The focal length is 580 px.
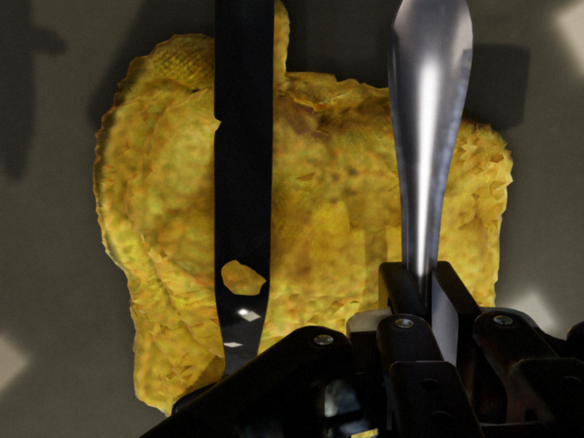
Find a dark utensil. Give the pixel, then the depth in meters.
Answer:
[243,27], 0.190 meters

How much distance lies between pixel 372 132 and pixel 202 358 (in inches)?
4.40

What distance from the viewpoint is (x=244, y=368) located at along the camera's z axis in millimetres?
110

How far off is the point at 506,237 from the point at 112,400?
20.8 cm

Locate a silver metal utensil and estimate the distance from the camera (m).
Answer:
(443, 30), 0.138 m

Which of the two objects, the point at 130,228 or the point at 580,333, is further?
the point at 130,228

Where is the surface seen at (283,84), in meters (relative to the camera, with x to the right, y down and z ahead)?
(-0.003, -0.049, 0.209)

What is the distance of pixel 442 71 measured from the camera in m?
0.14

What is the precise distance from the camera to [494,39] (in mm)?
229

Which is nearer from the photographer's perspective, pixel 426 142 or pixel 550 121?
pixel 426 142

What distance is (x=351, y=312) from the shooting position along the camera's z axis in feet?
0.74

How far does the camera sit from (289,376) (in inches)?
4.24

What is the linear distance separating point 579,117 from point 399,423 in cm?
19.5

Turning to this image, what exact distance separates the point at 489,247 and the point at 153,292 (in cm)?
13.9

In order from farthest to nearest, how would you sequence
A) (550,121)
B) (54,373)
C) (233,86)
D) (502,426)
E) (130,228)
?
(54,373) > (550,121) > (130,228) > (233,86) > (502,426)

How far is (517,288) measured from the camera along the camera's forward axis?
0.27 metres

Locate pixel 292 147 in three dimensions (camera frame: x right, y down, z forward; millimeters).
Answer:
(0, -26, 209)

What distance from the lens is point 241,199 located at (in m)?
0.20

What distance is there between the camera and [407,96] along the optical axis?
145mm
